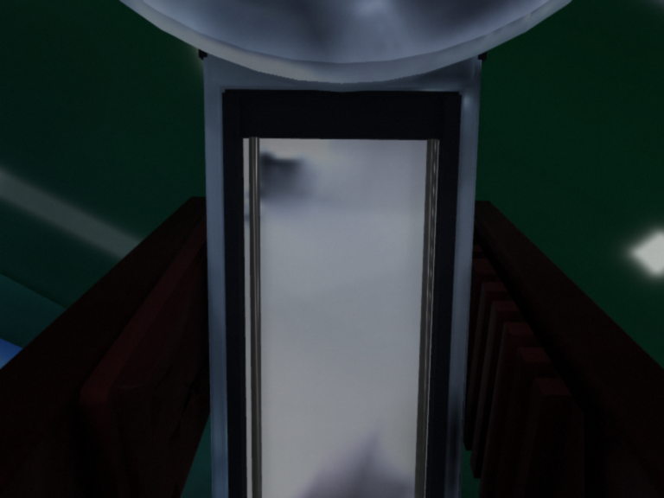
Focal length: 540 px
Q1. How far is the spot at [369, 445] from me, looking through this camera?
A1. 0.065 m

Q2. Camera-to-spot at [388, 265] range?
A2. 0.062 m

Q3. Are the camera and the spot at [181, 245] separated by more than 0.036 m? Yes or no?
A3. yes

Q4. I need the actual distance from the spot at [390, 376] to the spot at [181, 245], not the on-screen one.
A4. 0.029 m

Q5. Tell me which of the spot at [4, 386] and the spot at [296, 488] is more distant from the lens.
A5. the spot at [296, 488]

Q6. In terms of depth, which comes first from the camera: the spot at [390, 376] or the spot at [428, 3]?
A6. the spot at [428, 3]

